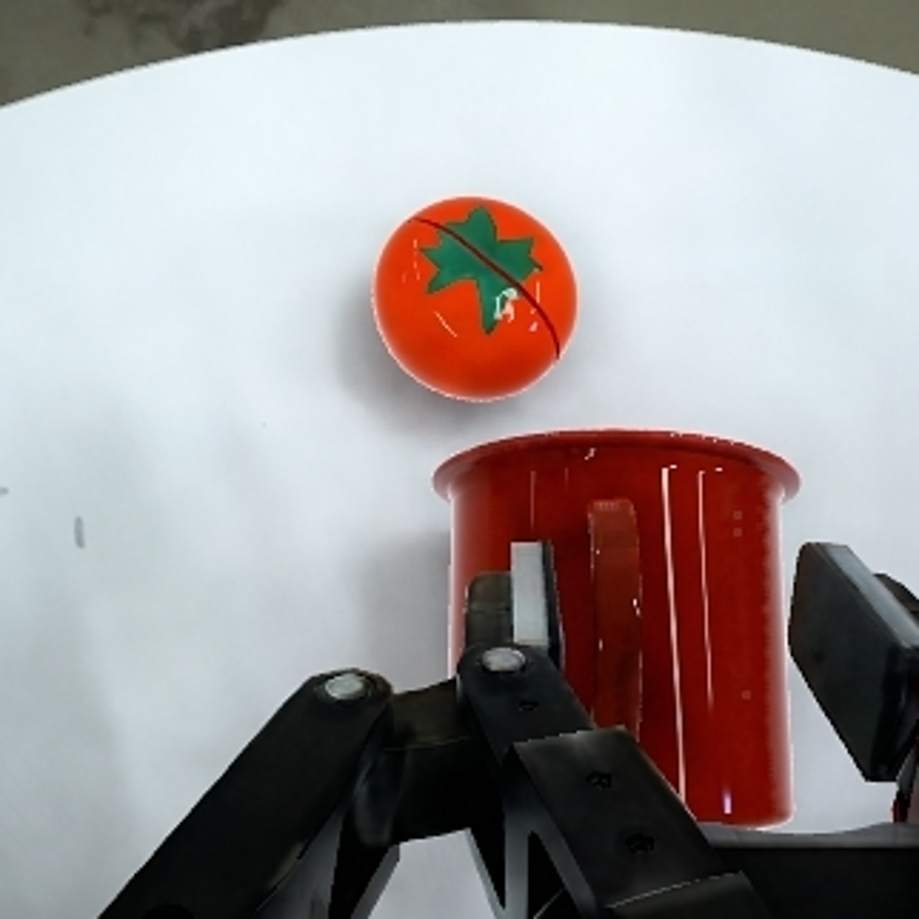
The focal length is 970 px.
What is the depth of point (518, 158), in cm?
32.7
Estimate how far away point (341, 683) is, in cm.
11.4
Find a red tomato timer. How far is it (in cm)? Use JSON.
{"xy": [466, 281], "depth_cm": 26.1}
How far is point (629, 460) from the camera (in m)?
0.209
